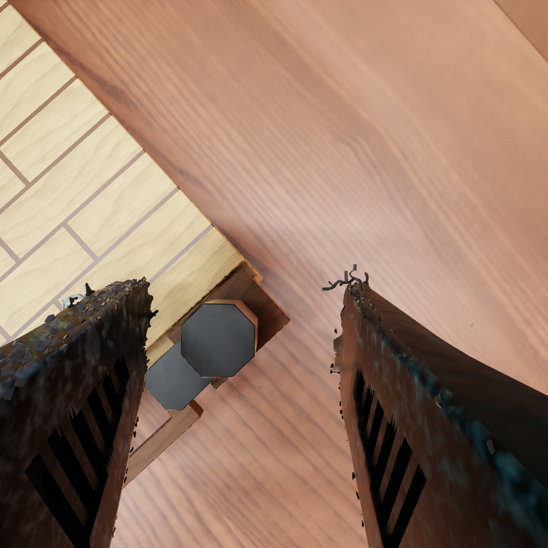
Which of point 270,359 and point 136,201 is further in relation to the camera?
point 270,359

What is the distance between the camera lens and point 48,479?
0.054m

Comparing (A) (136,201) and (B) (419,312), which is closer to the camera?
(A) (136,201)

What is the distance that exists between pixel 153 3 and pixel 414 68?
171 millimetres

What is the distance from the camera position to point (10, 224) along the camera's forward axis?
111 millimetres

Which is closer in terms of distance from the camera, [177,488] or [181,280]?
[181,280]

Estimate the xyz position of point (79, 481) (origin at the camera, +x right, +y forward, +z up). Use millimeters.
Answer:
(-31, 63, -33)

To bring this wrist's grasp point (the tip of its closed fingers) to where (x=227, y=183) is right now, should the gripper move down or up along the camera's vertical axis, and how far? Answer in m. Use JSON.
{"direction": "up", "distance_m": 0.064}

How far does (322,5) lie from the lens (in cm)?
25.7

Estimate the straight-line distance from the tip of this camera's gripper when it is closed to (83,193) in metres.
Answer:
0.059

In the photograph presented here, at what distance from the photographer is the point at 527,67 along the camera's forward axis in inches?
10.16

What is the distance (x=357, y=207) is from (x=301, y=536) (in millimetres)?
207

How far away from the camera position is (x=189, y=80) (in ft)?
0.837

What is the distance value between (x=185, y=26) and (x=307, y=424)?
0.262 metres

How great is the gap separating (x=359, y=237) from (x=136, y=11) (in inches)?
7.93

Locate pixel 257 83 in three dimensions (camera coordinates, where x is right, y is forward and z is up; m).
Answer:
(-0.011, 0.256, 0.121)

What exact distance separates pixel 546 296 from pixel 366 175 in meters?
0.137

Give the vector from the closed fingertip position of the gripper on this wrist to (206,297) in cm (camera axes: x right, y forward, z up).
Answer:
(-1.2, 2.8, 0.1)

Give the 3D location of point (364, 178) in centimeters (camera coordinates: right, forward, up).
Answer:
(5.7, 25.5, 6.1)

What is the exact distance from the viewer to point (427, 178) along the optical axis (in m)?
0.256

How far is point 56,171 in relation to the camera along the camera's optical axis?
111 millimetres

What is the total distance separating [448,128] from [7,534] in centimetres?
28.2

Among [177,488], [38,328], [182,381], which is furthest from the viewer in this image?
[177,488]

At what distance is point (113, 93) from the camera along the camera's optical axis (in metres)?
0.254

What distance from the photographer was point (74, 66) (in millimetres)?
254

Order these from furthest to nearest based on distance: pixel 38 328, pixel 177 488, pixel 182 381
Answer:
pixel 177 488 > pixel 182 381 > pixel 38 328

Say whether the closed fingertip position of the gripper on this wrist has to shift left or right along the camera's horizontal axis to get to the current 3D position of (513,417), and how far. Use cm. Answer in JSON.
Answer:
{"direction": "right", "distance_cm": 3.0}
